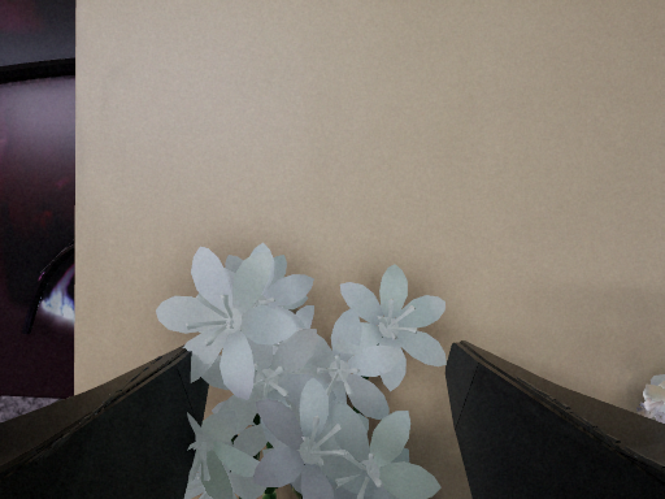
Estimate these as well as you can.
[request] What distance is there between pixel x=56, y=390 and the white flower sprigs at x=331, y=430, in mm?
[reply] 416 mm
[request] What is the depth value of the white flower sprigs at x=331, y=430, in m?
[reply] 0.098 m
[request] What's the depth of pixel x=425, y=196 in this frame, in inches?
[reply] 5.4 in
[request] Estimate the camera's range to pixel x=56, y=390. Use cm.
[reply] 43.1 cm
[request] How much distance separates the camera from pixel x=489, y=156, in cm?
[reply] 13.8 cm
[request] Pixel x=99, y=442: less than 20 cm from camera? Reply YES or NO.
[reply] YES
